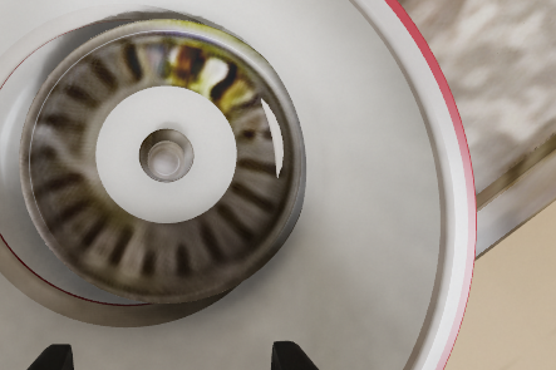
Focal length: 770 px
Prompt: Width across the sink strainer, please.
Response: about 3.2 in

